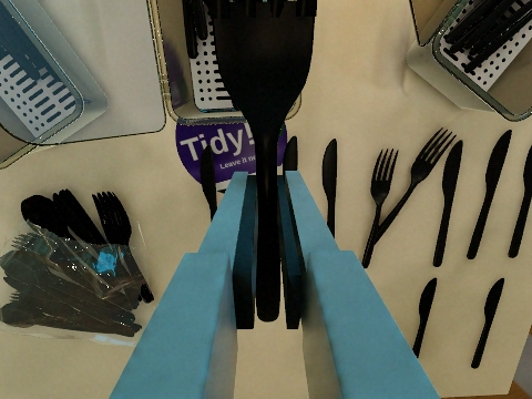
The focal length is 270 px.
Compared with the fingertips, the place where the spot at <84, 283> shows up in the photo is lower.
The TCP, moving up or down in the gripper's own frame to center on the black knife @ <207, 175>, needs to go 7.2 cm down.
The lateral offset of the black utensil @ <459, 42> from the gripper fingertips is 18.1 cm to the right.
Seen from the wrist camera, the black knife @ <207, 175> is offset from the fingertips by 6.4 cm to the left.
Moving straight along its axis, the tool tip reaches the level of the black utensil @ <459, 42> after 21.5 cm.
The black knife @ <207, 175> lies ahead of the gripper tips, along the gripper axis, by 20.7 cm.
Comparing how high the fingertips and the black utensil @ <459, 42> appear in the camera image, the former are lower.
